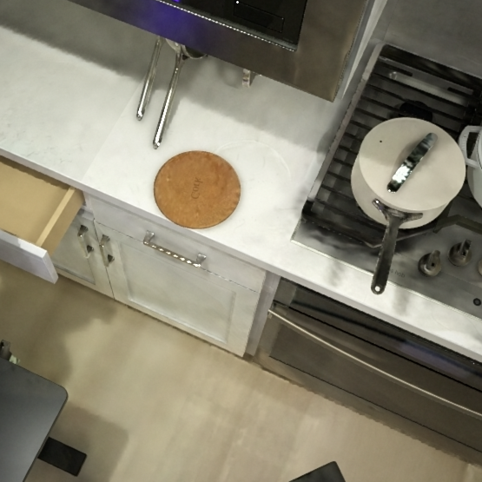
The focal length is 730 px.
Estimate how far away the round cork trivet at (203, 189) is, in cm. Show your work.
True size ≈ 18.3 cm
Edges: (153, 189), (240, 189)
Apparent size = 240 − 153 = 87 px
Depth = focal length × true size ÷ apparent size = 730 × 18.3 ÷ 87 = 153.6 cm
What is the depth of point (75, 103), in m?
1.632
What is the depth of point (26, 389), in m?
1.561
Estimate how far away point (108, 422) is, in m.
2.264
